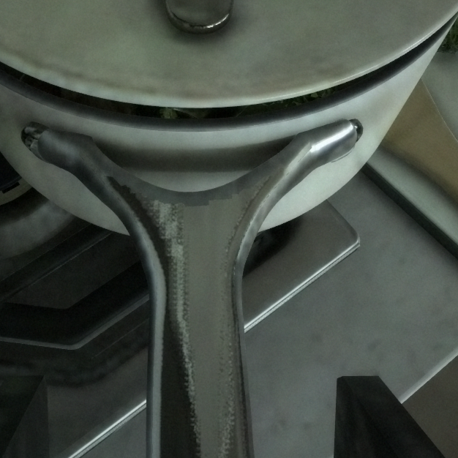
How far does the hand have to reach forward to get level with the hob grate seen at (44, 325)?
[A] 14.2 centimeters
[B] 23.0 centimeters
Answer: [A] 14.2 centimeters
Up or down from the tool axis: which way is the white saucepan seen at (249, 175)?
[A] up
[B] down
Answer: [A] up
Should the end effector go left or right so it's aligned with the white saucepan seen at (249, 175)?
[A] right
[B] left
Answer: [A] right
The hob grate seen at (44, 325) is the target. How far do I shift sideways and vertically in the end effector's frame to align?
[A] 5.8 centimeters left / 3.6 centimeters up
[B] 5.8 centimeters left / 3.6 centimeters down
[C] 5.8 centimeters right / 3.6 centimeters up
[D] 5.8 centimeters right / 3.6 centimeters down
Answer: [B] 5.8 centimeters left / 3.6 centimeters down
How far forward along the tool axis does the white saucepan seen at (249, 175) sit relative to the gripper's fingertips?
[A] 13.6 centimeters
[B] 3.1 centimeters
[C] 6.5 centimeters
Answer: [C] 6.5 centimeters
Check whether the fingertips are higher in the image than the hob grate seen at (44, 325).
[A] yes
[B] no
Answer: [B] no
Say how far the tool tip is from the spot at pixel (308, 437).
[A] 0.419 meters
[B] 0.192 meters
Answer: [B] 0.192 meters
